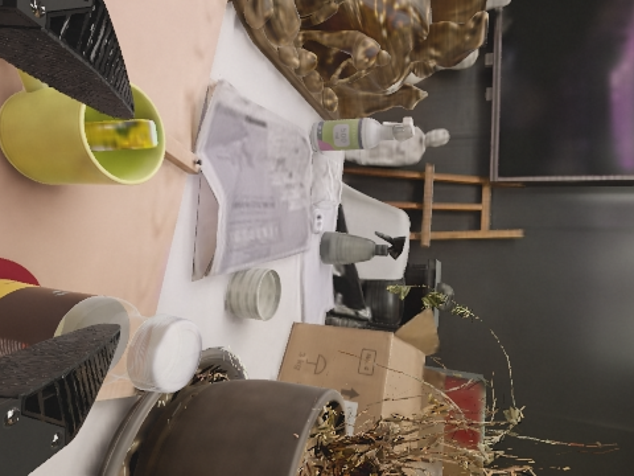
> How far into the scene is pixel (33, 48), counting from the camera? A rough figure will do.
approx. 4 in
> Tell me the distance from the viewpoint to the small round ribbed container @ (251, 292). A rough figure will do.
approx. 23 in
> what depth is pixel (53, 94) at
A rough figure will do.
approx. 11 in
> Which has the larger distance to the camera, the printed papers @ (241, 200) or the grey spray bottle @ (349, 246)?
the grey spray bottle
